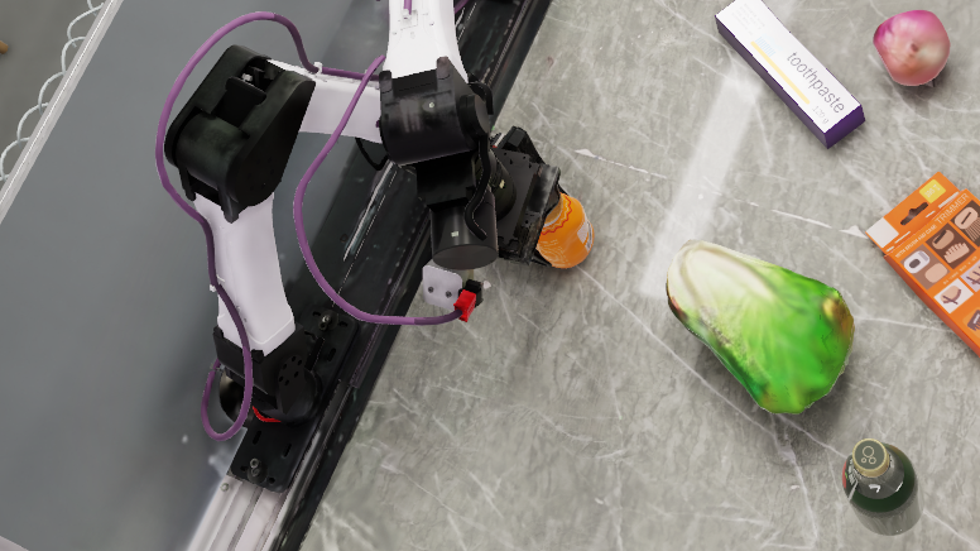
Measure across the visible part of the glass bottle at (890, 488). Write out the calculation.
Physical size ≈ 6.3 cm
Opposite edges: (848, 502), (919, 479)
Size in pixels = √((919 − 848)² + (502 − 479)²) = 75 px
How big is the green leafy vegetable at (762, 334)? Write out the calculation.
Physical size ≈ 17.7 cm
Opposite edges: (666, 298), (844, 365)
Size in pixels = √((844 − 666)² + (365 − 298)²) = 190 px
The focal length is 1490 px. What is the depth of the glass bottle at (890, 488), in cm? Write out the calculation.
Depth = focal length × physical size / size in pixels = 1490 × 6.3 / 75 = 125.2 cm
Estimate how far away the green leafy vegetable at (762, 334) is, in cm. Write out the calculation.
Depth = focal length × physical size / size in pixels = 1490 × 17.7 / 190 = 138.8 cm
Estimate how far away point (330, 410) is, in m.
1.589
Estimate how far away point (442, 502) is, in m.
1.506
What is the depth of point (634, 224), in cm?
156.5
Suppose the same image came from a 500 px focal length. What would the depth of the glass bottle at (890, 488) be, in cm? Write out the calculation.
Depth = focal length × physical size / size in pixels = 500 × 6.3 / 75 = 42.0 cm
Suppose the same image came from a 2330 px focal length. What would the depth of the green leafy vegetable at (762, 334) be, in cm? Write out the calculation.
Depth = focal length × physical size / size in pixels = 2330 × 17.7 / 190 = 217.1 cm
